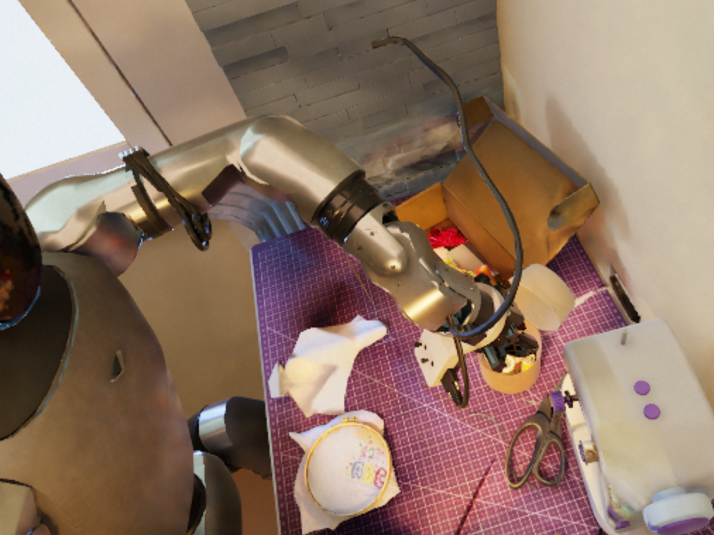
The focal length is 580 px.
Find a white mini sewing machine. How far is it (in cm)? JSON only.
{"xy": [644, 384], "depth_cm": 45.8}
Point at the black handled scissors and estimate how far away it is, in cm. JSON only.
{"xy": [543, 418], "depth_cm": 64.0}
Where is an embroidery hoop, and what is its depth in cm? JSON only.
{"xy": [356, 483], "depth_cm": 63.6}
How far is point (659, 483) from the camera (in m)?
0.45
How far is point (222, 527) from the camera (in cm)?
67.4
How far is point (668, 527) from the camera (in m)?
0.42
